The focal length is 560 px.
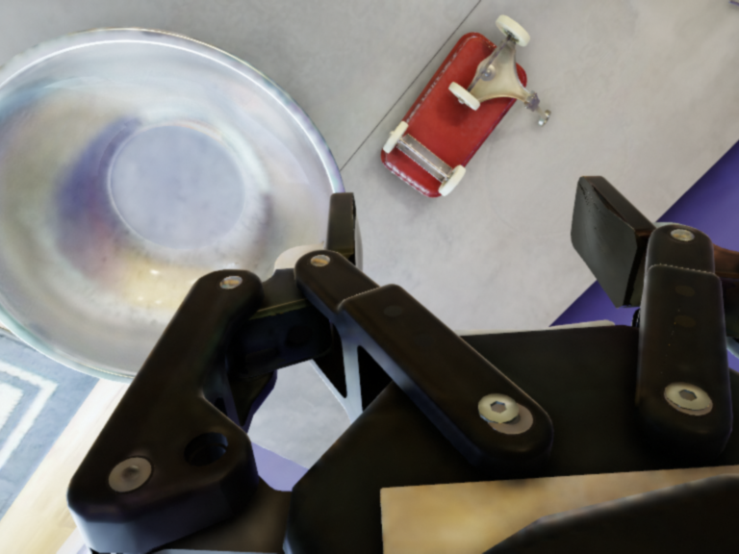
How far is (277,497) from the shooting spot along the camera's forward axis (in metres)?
0.08

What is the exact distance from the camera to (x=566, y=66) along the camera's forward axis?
14.57 inches

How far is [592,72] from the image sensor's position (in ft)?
1.23

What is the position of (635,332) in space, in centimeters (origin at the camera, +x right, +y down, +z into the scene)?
(4.6, 1.0, 9.6)

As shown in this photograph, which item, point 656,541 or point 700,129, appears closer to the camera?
point 656,541

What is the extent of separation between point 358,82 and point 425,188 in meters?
0.08

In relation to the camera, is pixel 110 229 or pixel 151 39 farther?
pixel 110 229

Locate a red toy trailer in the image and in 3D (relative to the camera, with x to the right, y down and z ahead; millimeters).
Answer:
(449, 98), at (49, -109, 343)

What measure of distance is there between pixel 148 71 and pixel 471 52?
184 mm

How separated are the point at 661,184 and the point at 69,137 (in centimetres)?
40.5

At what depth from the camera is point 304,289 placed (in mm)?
116

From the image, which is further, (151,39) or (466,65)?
(466,65)

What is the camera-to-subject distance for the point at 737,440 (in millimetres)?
74

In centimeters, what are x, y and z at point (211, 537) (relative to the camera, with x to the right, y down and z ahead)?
(-2.1, 3.5, 7.6)

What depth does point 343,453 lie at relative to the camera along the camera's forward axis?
7.8cm

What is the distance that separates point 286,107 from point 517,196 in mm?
197

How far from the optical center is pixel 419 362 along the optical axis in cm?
8.4

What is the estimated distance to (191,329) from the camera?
10.2 centimetres
